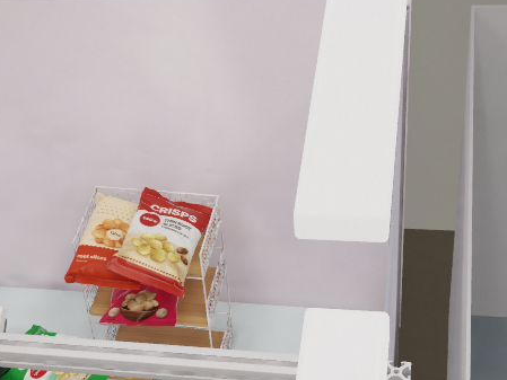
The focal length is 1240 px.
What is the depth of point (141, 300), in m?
2.922
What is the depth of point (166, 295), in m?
2.920
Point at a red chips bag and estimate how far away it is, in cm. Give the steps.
Position in the image: (167, 250)
Edge pixels: (130, 227), (194, 252)
Apparent size = sqrt((194 - 130)**2 + (252 - 227)**2) = 69 px
Real size ~ 15.6 cm
Distance = focal length * real size / apparent size = 1240 * 15.6 / 69 = 280.3 cm
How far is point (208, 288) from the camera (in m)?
3.006
